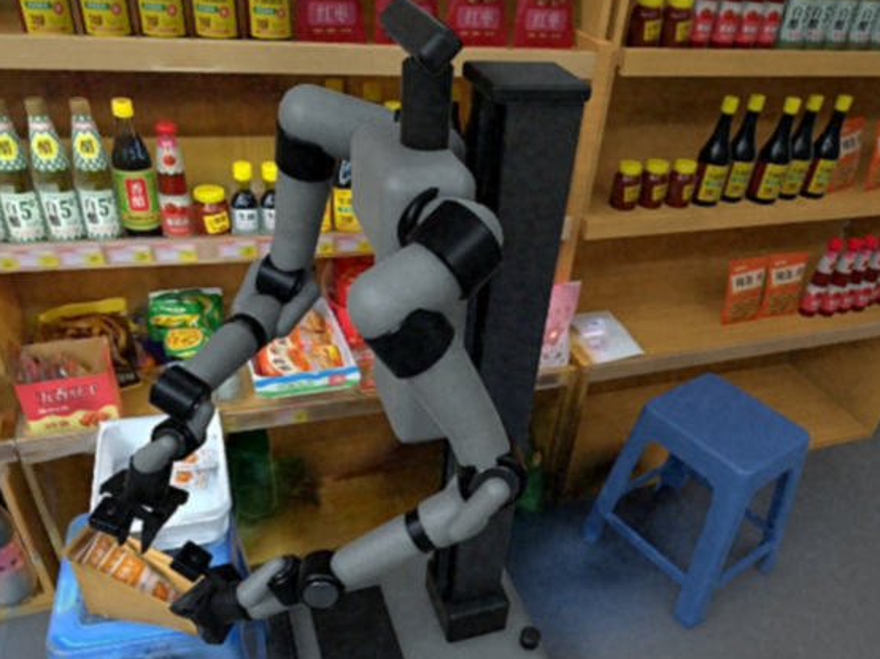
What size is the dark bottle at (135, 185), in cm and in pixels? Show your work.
True size ≈ 20.3 cm
Opposite edges: (122, 117), (146, 237)
Size in the image = √((146 − 122)² + (237 − 117)²) = 122 px
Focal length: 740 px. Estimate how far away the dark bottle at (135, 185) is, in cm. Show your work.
Depth = focal length × true size ÷ size in the image = 740 × 20.3 ÷ 122 = 123.1 cm
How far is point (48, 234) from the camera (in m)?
1.32
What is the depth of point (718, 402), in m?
1.76
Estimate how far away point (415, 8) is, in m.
0.81
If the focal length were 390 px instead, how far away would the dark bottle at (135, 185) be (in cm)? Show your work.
Depth = focal length × true size ÷ size in the image = 390 × 20.3 ÷ 122 = 64.9 cm
